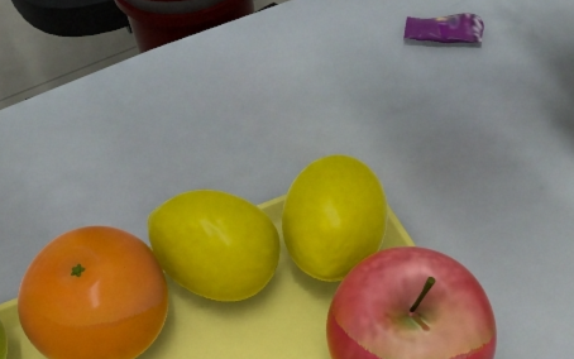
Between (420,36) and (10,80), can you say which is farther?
(10,80)

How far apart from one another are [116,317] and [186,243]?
0.053 meters

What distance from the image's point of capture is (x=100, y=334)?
337 mm

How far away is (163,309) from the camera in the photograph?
36.4cm

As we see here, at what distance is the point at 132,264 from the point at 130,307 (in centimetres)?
2.2

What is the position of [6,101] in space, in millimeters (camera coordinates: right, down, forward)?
(-644, -179, 1603)

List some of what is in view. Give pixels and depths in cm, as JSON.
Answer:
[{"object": "purple candy wrapper", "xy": [440, 28], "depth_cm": 52.6}, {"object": "red apple", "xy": [424, 338], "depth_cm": 30.8}, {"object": "yellow lemon", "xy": [186, 230], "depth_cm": 36.7}, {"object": "orange", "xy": [85, 307], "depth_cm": 33.6}]

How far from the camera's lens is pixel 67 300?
337 millimetres

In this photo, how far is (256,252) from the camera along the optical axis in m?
0.367

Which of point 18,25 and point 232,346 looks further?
point 18,25

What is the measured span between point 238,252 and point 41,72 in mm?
1439

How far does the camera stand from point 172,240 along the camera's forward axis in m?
0.369

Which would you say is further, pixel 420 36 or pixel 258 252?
pixel 420 36

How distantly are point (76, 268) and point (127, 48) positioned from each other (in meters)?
1.421

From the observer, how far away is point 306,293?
402 mm

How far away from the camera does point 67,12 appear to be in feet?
3.356

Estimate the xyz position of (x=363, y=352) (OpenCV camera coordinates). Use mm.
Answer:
(34, 78, 313)

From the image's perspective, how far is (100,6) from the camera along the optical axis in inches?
40.38
